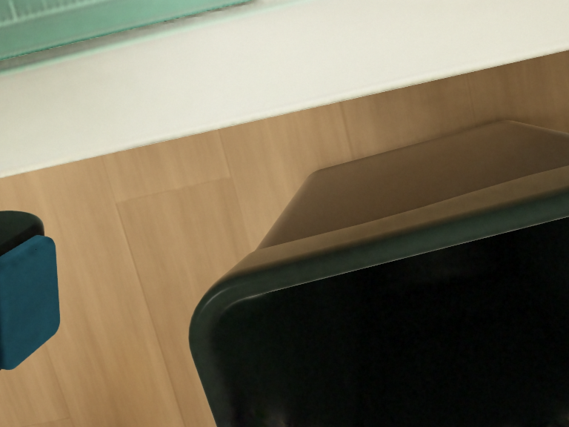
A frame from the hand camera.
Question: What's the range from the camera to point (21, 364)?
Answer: 124.9 centimeters.

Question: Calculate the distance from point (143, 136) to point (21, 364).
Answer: 106.6 centimeters.

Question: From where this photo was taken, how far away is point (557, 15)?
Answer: 27.3 centimeters.

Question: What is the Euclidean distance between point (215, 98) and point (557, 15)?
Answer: 13.6 centimeters.

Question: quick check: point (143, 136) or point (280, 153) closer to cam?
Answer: Point (143, 136).

